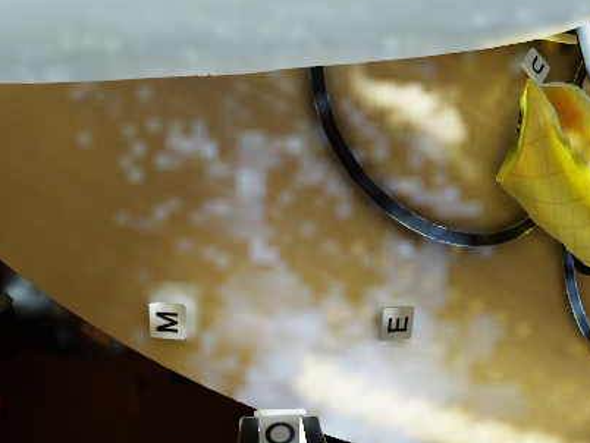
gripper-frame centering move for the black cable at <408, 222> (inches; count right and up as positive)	3, 3
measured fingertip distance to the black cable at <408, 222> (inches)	5
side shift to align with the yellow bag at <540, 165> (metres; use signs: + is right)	0.14
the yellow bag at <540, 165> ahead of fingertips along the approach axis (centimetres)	3
